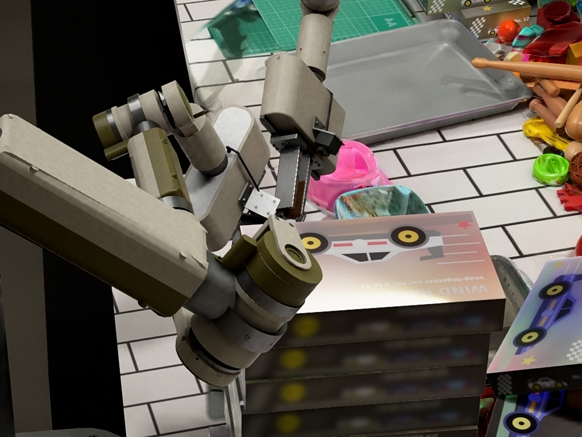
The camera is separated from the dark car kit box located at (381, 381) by 1.86 m.
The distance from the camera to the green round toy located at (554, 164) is 2.52 m.
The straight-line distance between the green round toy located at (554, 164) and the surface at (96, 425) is 0.78 m.
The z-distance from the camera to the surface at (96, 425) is 2.74 m.
